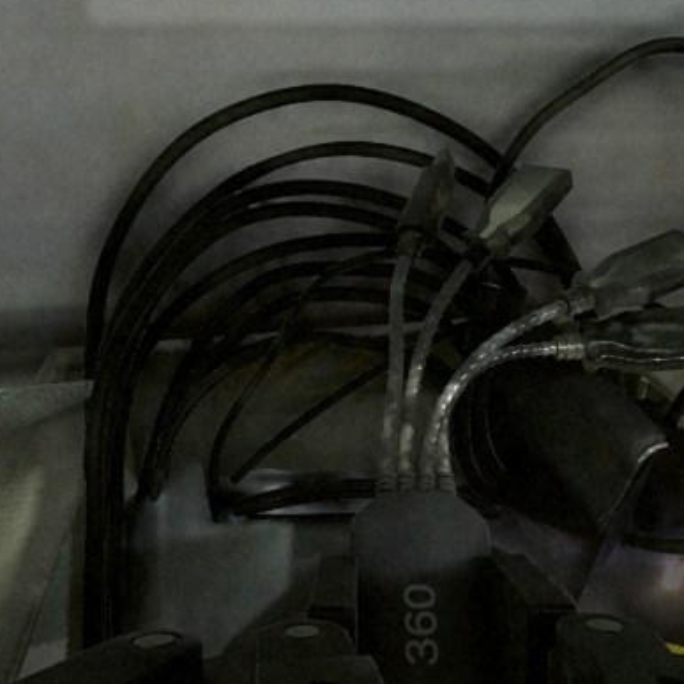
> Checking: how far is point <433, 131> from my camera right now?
Estimated at 224 mm.
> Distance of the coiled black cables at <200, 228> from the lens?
The coiled black cables at <200, 228> sits about 209 mm away.
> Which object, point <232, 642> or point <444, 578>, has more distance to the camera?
It would be point <444, 578>.
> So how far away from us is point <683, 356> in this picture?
About 174 mm.
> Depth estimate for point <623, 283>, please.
It's roughly 174 mm from the lens.
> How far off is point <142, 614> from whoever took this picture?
Around 185 mm.
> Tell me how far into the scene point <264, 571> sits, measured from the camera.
198 mm, roughly.
